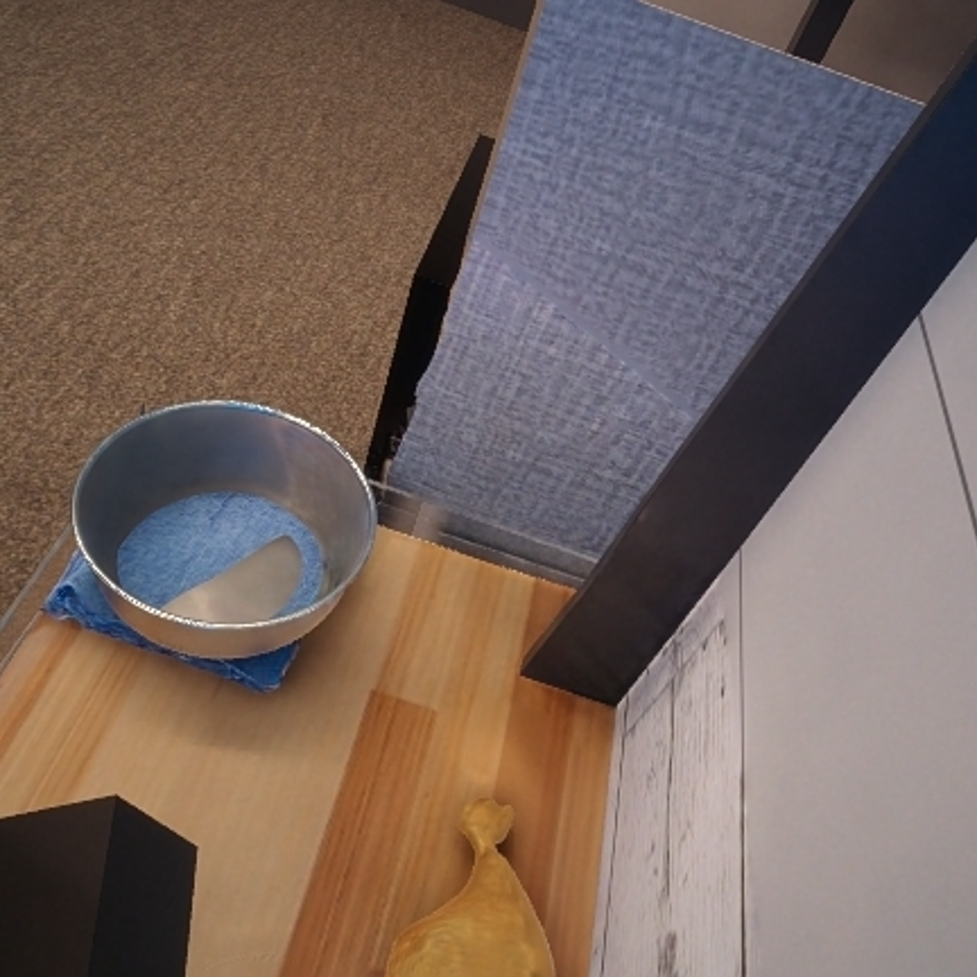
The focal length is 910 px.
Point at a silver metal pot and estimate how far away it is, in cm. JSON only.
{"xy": [344, 514], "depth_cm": 40.1}
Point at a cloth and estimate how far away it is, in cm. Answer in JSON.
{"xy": [234, 530], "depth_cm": 40.3}
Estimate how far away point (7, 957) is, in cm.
12.1
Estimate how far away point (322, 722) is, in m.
0.366
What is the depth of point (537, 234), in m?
0.367
